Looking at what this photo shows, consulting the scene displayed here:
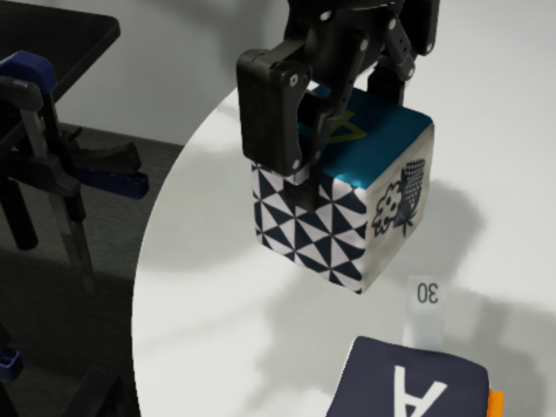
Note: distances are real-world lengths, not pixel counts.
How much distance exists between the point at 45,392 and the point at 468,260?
1.037 metres

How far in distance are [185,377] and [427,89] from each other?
438 millimetres

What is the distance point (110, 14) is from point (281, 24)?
16.35 inches

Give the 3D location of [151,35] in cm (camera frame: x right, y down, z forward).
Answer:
(-28.9, -39.5, 174.7)

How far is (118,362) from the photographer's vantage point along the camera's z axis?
4.854ft

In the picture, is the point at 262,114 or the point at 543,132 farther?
the point at 543,132

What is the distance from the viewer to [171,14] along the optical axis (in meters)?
1.689

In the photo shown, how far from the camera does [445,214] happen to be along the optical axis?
0.690 metres

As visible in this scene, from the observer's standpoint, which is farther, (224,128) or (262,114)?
(224,128)

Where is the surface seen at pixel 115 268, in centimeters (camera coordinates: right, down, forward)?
(-35.3, 13.1, 166.0)

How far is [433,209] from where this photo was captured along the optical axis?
2.283 ft

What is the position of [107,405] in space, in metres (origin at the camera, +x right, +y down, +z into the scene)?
(-0.289, 0.334, 1.292)

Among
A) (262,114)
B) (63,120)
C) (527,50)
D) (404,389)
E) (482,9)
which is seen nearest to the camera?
(262,114)

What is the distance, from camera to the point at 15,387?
4.759ft

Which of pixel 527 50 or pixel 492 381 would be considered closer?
pixel 492 381

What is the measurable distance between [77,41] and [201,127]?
17.9 centimetres

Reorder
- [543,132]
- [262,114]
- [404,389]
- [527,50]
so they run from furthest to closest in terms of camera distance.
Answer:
[527,50], [543,132], [404,389], [262,114]

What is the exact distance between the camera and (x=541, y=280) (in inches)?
24.74

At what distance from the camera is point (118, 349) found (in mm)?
1502

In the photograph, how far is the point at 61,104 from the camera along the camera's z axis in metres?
1.998

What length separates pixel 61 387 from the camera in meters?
1.445

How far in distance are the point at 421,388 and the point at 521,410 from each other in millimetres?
203

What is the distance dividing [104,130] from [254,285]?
1.465m
